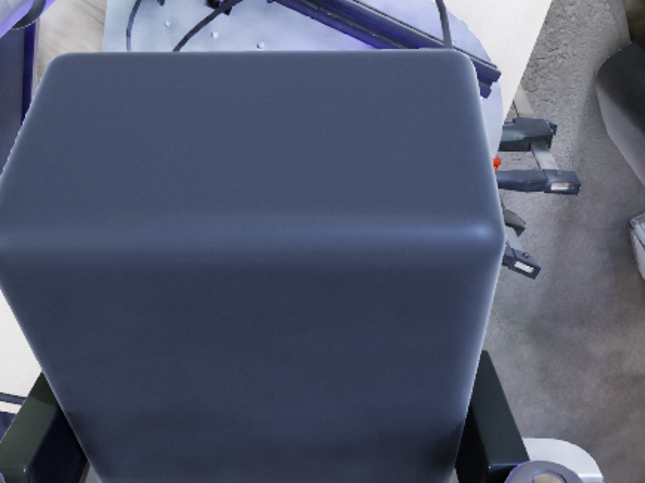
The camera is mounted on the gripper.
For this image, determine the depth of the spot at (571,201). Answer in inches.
64.5 inches
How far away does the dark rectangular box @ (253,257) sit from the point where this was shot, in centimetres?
10.9 centimetres
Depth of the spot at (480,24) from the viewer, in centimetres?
68.8 centimetres
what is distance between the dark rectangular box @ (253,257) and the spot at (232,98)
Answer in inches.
1.2 inches
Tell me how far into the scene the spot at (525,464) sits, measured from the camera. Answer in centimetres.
12.4 centimetres
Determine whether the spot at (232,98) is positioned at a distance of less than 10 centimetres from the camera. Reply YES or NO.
NO
